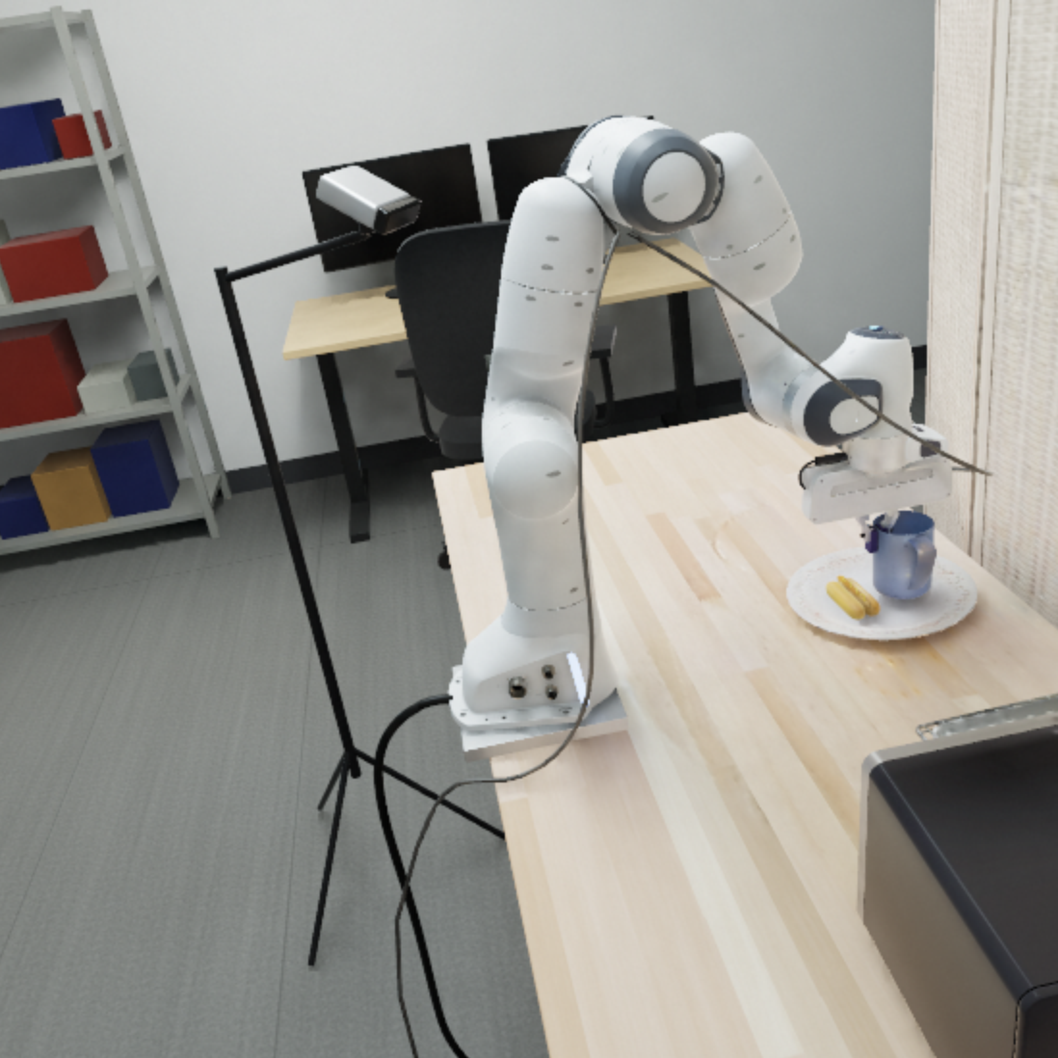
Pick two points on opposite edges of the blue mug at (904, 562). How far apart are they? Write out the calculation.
Real span ~ 12.7 cm
Edges: (904, 511), (904, 599)
Span in the image = 599 - 511 = 88 px
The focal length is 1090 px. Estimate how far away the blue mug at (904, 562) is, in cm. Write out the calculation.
Depth = focal length * real span / span in the image = 1090 * 12.7 / 88 = 157.3 cm
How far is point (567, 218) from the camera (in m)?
1.129
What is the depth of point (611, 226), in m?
1.171
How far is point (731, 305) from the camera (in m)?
1.303
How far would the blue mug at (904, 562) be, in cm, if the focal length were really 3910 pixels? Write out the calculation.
Depth = focal length * real span / span in the image = 3910 * 12.7 / 88 = 564.3 cm
